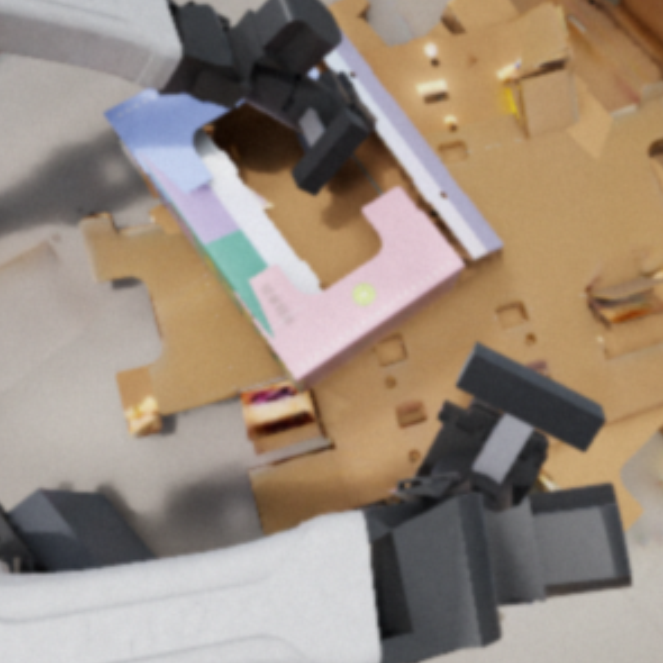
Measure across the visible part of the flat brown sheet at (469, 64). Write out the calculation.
Actual size ≈ 12.9 cm
Opposite edges: (461, 33), (483, 118)
Size in pixels = √((483 − 461)² + (118 − 33)²) = 88 px
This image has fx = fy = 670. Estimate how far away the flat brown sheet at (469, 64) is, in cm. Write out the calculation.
Depth = focal length × actual size / size in pixels = 670 × 12.9 / 88 = 98.2 cm
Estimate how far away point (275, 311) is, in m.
0.778
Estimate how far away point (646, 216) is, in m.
0.961
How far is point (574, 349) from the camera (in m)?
0.913
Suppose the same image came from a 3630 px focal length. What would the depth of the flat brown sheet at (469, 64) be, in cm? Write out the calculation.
Depth = focal length × actual size / size in pixels = 3630 × 12.9 / 88 = 532.1 cm
